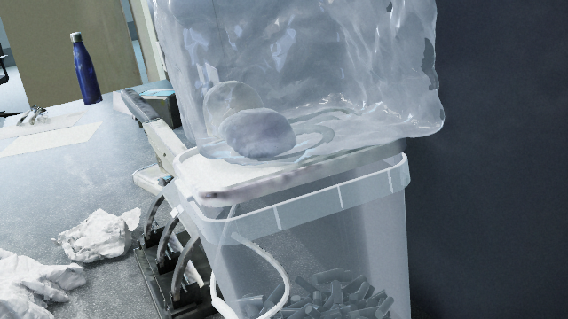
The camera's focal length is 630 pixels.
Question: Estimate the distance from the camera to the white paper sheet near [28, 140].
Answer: Roughly 1991 mm.

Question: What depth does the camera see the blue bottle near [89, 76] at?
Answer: Roughly 2327 mm.

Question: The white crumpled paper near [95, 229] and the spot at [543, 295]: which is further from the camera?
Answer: The white crumpled paper near [95, 229].

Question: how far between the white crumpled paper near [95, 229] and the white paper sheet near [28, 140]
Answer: Roughly 1032 mm.

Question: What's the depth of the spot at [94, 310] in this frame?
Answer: Roughly 932 mm.

